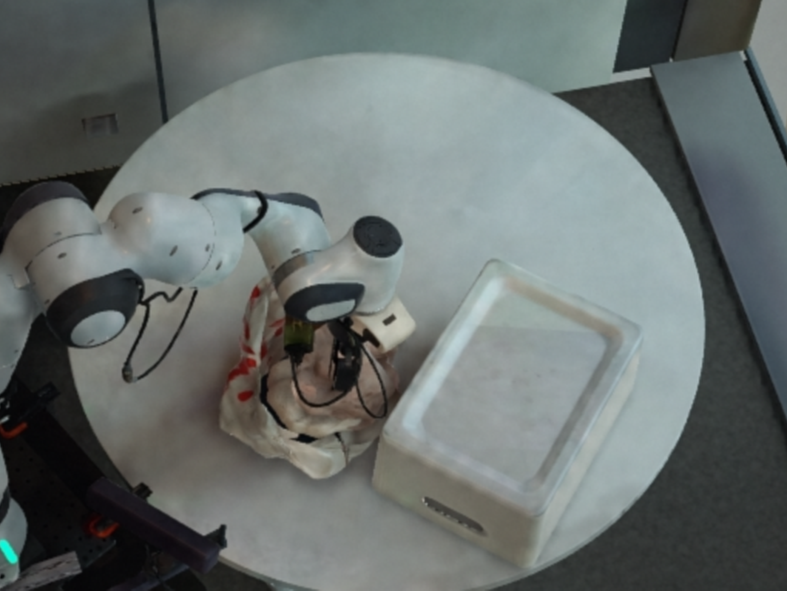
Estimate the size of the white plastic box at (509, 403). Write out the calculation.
Real size ~ 39.9 cm
Edge pixels: (441, 526), (572, 292)
Apparent size = sqrt((572 - 441)**2 + (526 - 292)**2) = 268 px
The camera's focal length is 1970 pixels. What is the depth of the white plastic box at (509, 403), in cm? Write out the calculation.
Depth = focal length * real size / apparent size = 1970 * 39.9 / 268 = 293.3 cm
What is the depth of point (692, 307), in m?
3.134
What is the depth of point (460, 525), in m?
2.882
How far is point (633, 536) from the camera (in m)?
3.722
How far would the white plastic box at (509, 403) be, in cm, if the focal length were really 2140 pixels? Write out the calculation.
Depth = focal length * real size / apparent size = 2140 * 39.9 / 268 = 318.6 cm
